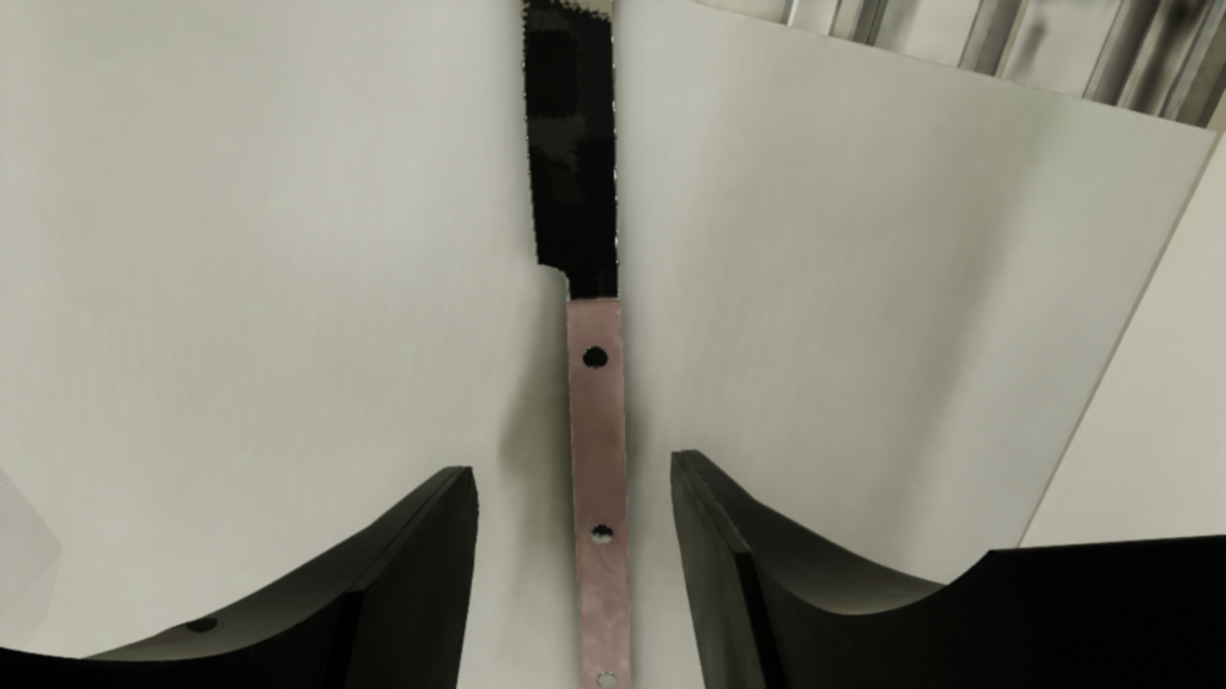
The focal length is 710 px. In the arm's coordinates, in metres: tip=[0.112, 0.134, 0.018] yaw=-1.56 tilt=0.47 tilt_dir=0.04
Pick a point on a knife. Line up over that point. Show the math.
Knife: pixel (574, 218)
Going straight down, the gripper lands at: (575, 404)
Error right in the picture ≈ 0.003 m
Error up in the picture ≈ 0.042 m
Picture right, in the arm's axes = (cos(yaw), sin(yaw)) = (cos(-1.56), sin(-1.56)) = (0.011, -1.000)
Picture up, in the arm's axes = (-sin(yaw), cos(yaw)) = (1.000, 0.011)
Move = error right × picture right + error up × picture up = 0.003 × (0.011, -1.000) + 0.042 × (1.000, 0.011) = (0.042, -0.003) m
Goal = tip + move = (0.112, 0.134) + (0.042, -0.003) = (0.154, 0.131) m
Distance to move = √(0.042² + (-0.003)²) = 0.042 m
Already lined up (within 0.02 m)? 0.042 ≥ 0.02, so no
